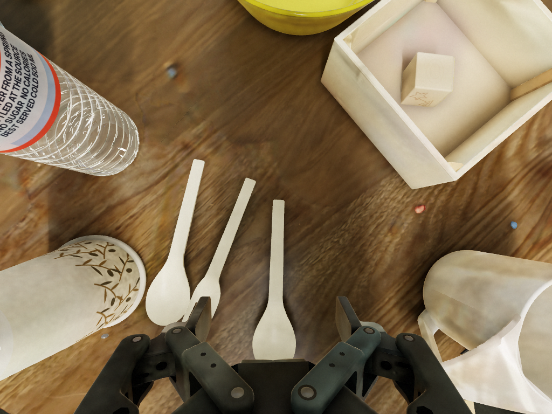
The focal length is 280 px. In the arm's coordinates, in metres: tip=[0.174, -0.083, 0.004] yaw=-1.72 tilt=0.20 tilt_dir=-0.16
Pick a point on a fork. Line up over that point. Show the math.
Fork: at (206, 285)
Going straight down, the gripper lands at: (274, 287)
Error right in the picture ≈ -0.061 m
Error up in the picture ≈ 0.000 m
Picture right, in the arm's axes = (cos(yaw), sin(yaw)) = (cos(-1.72), sin(-1.72)) = (-0.149, -0.989)
Picture up, in the arm's axes = (-sin(yaw), cos(yaw)) = (0.989, -0.149)
Move = error right · picture right + error up · picture up = -0.061 · (-0.149, -0.989) + 0.000 · (0.989, -0.149) = (0.009, 0.060) m
Target = tip + move = (0.174, -0.083) + (0.009, 0.060) = (0.183, -0.023) m
Length of the move = √(0.009² + 0.060²) = 0.061 m
Lined up before the move (within 0.02 m)? 0.061 ≥ 0.02, so no
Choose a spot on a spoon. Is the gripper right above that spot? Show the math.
Spoon: at (173, 290)
Going straight down, the gripper lands at: (274, 287)
Error right in the picture ≈ -0.090 m
Error up in the picture ≈ -0.004 m
Picture right, in the arm's axes = (cos(yaw), sin(yaw)) = (cos(-1.72), sin(-1.72)) = (-0.149, -0.989)
Picture up, in the arm's axes = (-sin(yaw), cos(yaw)) = (0.989, -0.149)
Move = error right · picture right + error up · picture up = -0.090 · (-0.149, -0.989) + (-0.004) · (0.989, -0.149) = (0.009, 0.090) m
Target = tip + move = (0.174, -0.083) + (0.009, 0.090) = (0.183, 0.007) m
Length of the move = √(0.009² + 0.090²) = 0.090 m
Lined up (within 0.02 m)? 0.090 ≥ 0.02, so no
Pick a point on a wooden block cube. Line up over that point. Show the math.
Wooden block cube: at (423, 82)
Going straight down, the gripper lands at: (274, 287)
Error right in the picture ≈ 0.119 m
Error up in the picture ≈ 0.169 m
Picture right, in the arm's axes = (cos(yaw), sin(yaw)) = (cos(-1.72), sin(-1.72)) = (-0.149, -0.989)
Picture up, in the arm's axes = (-sin(yaw), cos(yaw)) = (0.989, -0.149)
Move = error right · picture right + error up · picture up = 0.119 · (-0.149, -0.989) + 0.169 · (0.989, -0.149) = (0.149, -0.143) m
Target = tip + move = (0.174, -0.083) + (0.149, -0.143) = (0.323, -0.226) m
Length of the move = √(0.149² + (-0.143)²) = 0.207 m
Lined up before the move (within 0.02 m)? 0.207 ≥ 0.02, so no
